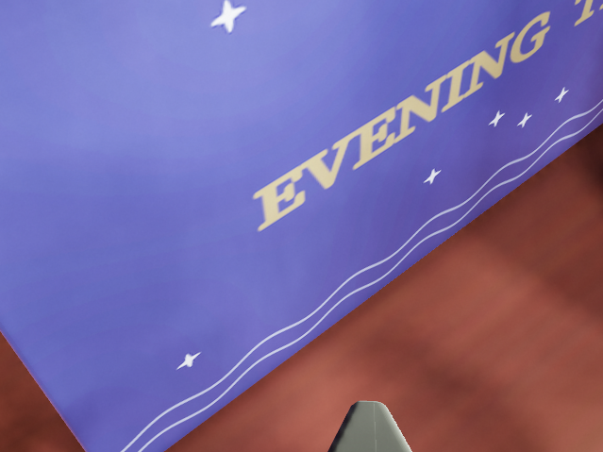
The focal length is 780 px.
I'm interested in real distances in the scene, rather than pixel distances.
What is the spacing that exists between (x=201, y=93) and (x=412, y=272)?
0.183 m

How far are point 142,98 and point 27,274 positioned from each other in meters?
0.052

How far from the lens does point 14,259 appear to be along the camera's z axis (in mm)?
186

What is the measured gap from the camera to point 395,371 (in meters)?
0.320

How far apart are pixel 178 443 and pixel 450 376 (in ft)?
0.360

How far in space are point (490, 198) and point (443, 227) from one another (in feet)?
0.102

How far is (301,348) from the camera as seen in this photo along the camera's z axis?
328 millimetres

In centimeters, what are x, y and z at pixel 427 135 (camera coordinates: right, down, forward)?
(4.5, -3.3, 27.7)

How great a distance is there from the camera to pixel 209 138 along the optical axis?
0.661 feet

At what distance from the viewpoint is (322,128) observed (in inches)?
9.12

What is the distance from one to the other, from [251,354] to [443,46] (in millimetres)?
135

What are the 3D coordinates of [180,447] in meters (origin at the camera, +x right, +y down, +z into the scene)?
(-0.045, 0.084, 0.307)

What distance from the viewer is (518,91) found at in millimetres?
302

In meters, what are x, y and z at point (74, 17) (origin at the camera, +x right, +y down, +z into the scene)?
(-0.044, -0.041, 0.152)

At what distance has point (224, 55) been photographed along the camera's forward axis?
185 millimetres

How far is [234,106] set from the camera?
7.86 inches

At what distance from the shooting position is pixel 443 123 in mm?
279
